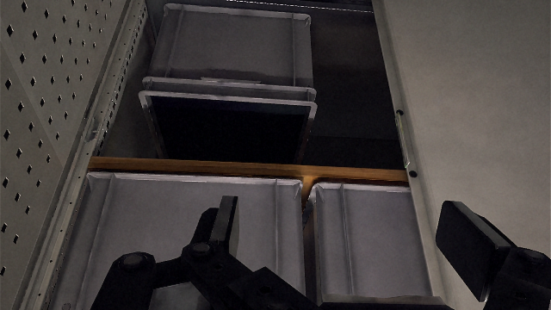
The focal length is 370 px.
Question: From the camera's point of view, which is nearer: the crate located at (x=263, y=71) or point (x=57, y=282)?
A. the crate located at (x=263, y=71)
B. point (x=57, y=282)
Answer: B

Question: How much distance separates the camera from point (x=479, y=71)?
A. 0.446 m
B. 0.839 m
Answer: B

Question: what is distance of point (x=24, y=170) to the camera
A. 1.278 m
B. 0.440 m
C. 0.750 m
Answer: B

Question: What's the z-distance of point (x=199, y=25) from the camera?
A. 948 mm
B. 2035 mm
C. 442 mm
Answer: A

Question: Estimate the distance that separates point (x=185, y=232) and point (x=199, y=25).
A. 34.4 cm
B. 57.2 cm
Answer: B

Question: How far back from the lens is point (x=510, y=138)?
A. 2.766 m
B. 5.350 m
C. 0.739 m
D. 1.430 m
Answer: C

